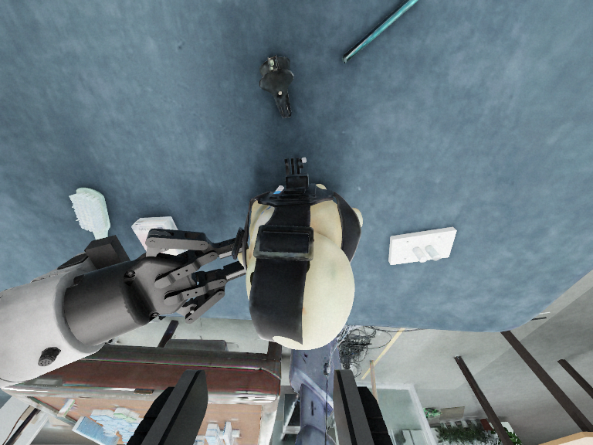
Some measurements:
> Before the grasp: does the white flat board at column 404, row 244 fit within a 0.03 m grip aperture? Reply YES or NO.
NO
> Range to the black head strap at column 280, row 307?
around 0.125 m
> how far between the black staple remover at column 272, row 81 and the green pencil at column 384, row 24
around 0.118 m
